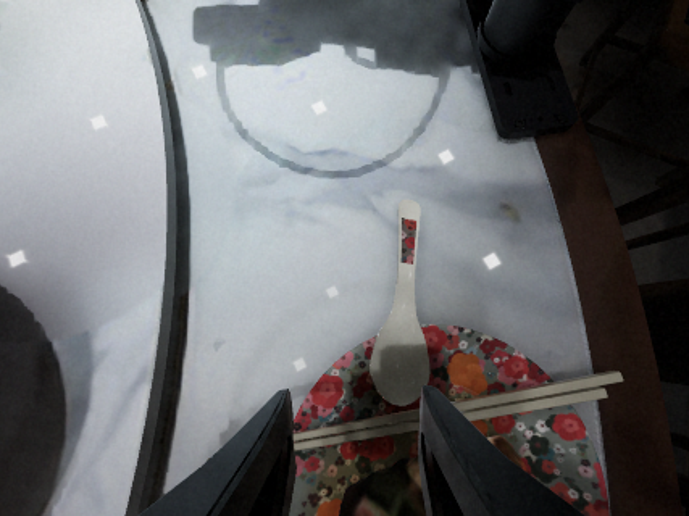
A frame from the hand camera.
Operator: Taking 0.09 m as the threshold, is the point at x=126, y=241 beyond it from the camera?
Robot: Yes
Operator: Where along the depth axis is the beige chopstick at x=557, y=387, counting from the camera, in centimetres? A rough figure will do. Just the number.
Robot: 19
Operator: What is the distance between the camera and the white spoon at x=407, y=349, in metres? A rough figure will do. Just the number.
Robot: 0.21
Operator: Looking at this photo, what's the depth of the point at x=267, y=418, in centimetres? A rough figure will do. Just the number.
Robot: 7
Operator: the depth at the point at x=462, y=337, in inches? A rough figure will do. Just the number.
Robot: 8
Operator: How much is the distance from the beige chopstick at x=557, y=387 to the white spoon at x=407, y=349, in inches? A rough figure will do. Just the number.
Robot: 4
